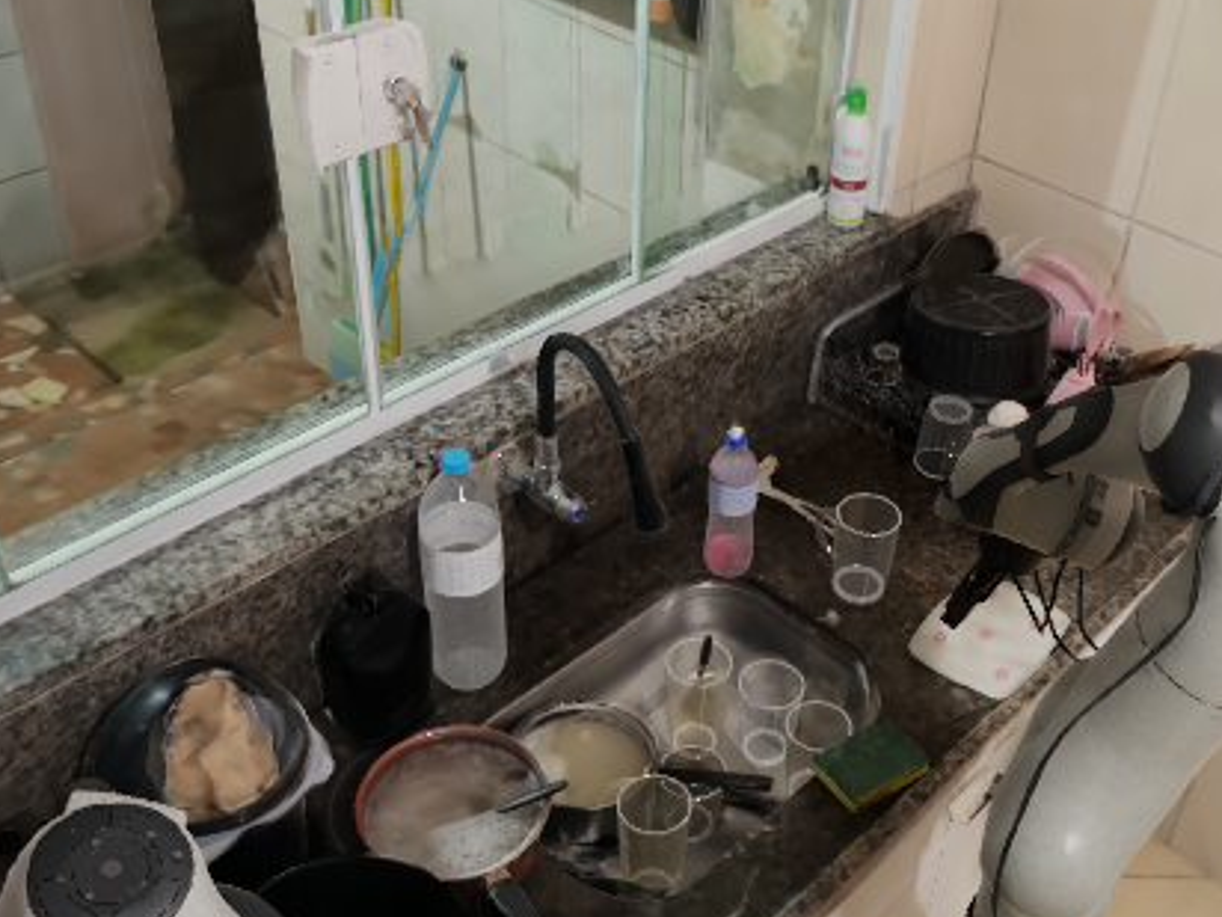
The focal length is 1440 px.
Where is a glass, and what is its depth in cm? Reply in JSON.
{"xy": [760, 743], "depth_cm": 177.4}
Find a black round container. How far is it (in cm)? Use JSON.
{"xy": [1001, 354], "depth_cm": 198.2}
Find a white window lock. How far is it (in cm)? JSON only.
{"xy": [360, 96], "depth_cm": 139.0}
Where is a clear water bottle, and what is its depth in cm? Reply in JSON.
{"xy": [467, 657], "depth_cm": 163.9}
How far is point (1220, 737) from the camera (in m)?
1.03
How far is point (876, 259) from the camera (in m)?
2.15
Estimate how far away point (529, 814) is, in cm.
147.2
